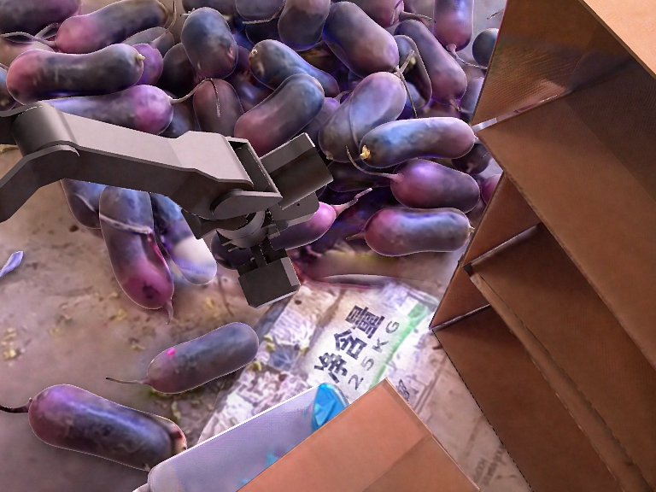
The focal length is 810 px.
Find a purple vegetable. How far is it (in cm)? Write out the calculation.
Location: (73, 405)
Opposite edges: (84, 453), (103, 398)
Size in pixels = √((103 − 84)² + (453 − 398)²) = 58 px
Actual size ≈ 6.3 cm
Depth = focal length × actual size ÷ size in pixels = 810 × 6.3 ÷ 58 = 88.0 cm
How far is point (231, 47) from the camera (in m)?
1.115
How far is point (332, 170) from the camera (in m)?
1.098
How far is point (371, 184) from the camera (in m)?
1.111
